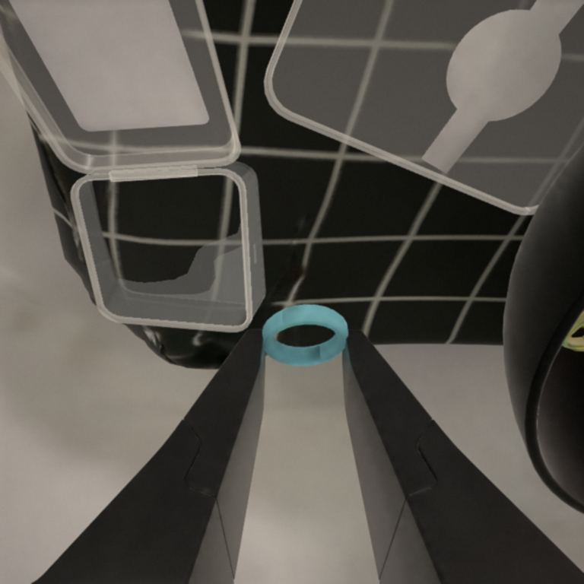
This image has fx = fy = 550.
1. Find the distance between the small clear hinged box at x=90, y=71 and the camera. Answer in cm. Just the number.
13.9
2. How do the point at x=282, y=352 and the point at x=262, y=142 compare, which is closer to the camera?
point at x=282, y=352
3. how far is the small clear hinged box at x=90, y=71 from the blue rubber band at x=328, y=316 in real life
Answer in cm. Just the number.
8.6
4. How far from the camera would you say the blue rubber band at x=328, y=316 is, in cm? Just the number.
12.4
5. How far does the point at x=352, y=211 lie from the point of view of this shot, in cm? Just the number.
19.1
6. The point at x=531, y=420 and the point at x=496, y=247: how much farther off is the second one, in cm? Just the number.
6.4
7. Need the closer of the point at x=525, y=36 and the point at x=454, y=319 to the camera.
point at x=525, y=36
